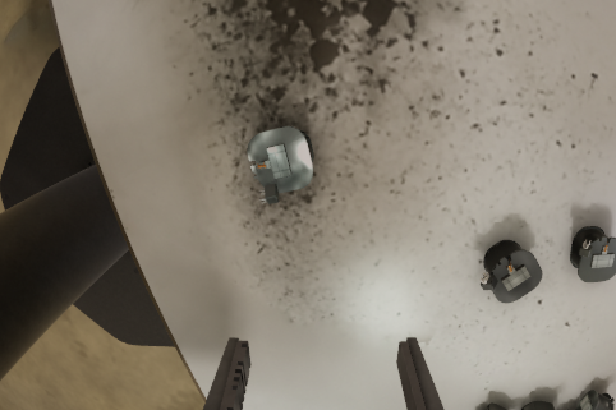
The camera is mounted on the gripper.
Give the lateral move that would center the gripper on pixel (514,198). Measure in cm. 11.8 cm to the right
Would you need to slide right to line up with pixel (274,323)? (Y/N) N
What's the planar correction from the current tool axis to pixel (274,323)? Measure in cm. 3.3 cm to the left, 6.8 cm down
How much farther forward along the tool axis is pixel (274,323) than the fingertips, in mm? around 114 mm
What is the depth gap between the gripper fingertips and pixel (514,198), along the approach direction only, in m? around 0.104 m
